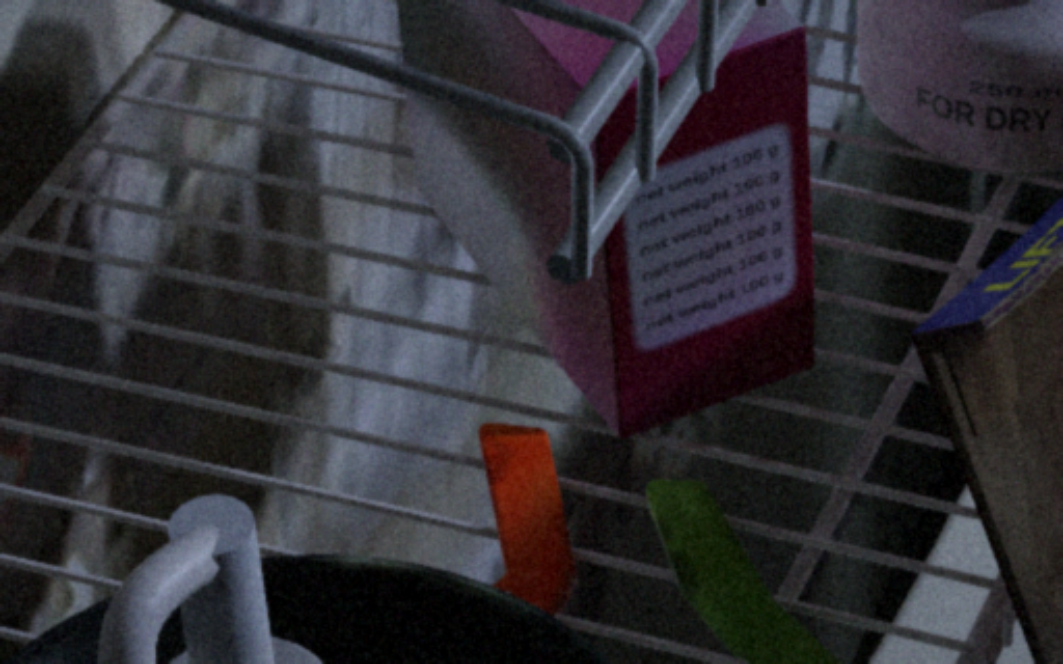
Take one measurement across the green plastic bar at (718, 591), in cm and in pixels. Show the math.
Physical span ~ 2.1 cm
Opposite edges: (695, 609), (753, 566)
Apparent span = sqrt((753 - 695)**2 + (609 - 566)**2) = 72 px
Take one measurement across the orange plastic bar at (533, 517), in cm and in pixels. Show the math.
Physical span ~ 2.0 cm
Opposite edges: (496, 521), (564, 515)
Apparent span = sqrt((564 - 496)**2 + (521 - 515)**2) = 68 px
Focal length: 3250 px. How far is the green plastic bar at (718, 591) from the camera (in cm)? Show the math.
Distance = focal length * physical span / apparent span = 3250 * 2.1 / 72 = 94.8 cm
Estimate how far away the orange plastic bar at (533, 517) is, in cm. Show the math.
Distance = focal length * physical span / apparent span = 3250 * 2.0 / 68 = 95.6 cm
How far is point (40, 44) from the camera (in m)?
1.05
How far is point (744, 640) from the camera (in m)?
0.89
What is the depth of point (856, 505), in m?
2.34
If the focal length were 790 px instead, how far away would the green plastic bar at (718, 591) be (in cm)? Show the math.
Distance = focal length * physical span / apparent span = 790 * 2.1 / 72 = 23.0 cm
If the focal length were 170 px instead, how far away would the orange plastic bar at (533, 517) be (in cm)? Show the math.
Distance = focal length * physical span / apparent span = 170 * 2.0 / 68 = 5.0 cm
